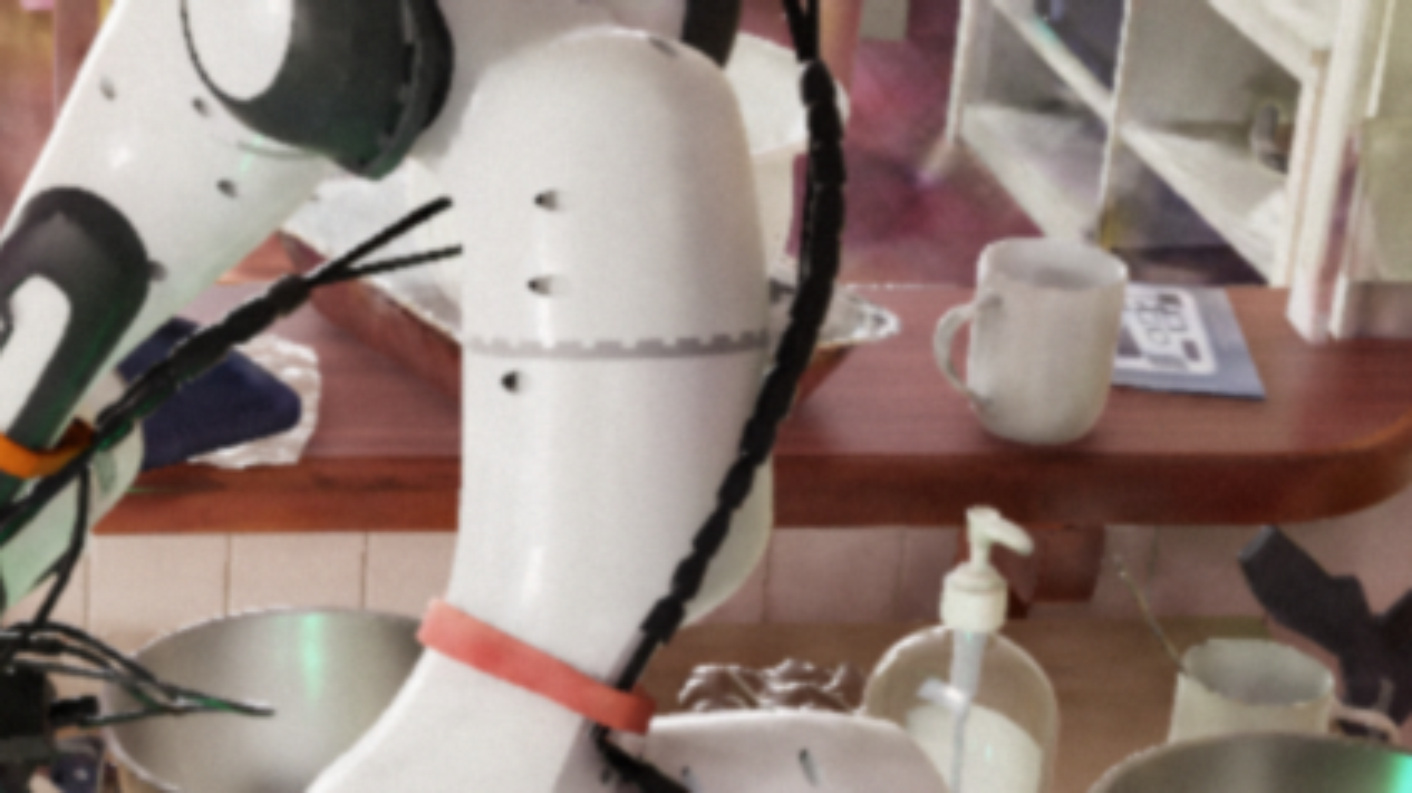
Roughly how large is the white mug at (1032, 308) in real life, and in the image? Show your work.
Actual span ≈ 11.9 cm
Edges: (1007, 437), (1047, 238)
Span in the image = √((1047 - 1007)² + (437 - 238)²) = 203 px
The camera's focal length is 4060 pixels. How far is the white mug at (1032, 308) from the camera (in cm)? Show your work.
Distance from the camera = focal length × actual span / span in the image = 4060 × 11.9 / 203 = 238.0 cm
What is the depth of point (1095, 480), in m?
2.266
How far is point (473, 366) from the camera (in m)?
1.426
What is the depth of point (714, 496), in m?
1.412
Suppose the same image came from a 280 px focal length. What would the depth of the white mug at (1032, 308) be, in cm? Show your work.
Distance from the camera = focal length × actual span / span in the image = 280 × 11.9 / 203 = 16.4 cm
